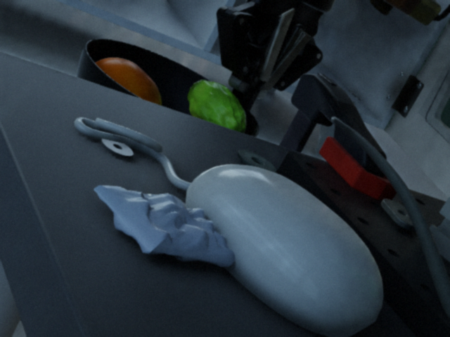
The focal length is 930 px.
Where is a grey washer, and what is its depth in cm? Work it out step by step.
Pixel: (121, 151)
Edge pixels: (101, 143), (133, 153)
Span in pixels = sqrt((133 - 101)**2 + (153 - 143)**2) = 34 px
Actual span ~ 1.4 cm
Distance from the camera = focal length * actual span / span in pixels = 930 * 1.4 / 34 = 38.3 cm
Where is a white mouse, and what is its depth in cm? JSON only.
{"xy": [320, 298], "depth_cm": 30.5}
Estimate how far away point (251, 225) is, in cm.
31.8
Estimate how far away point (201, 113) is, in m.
0.820
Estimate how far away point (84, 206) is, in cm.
31.4
